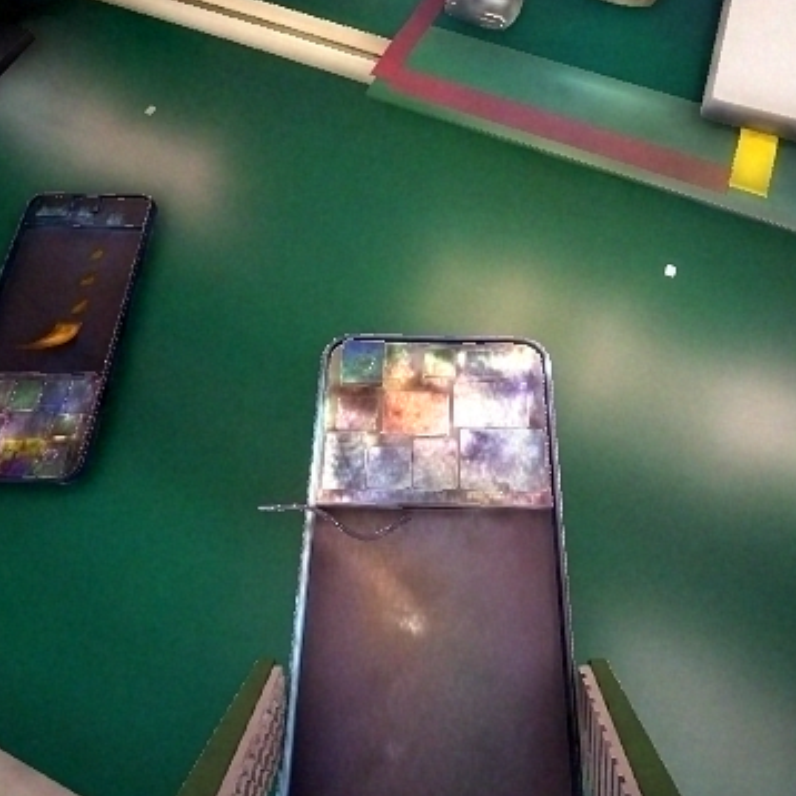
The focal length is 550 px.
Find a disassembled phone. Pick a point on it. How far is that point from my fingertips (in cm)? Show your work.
Where the fingertips would meet: at (432, 679), depth ≈ 15.1 cm
Disassembled phone: at (488, 710), depth ≈ 14.4 cm
Ahead = object depth − fingertip depth = 14.4 − 15.1 = -0.7 cm
Right of the fingertips ≈ 1.5 cm
Down from the fingertips ≈ 0.3 cm
Straight-line distance = √(ahead² + right² + down²) = √((-0.7)² + 1.5² + 0.3²) = 1.7 cm
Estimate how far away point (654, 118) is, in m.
0.359
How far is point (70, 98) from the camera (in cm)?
36.9
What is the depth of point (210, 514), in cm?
25.9
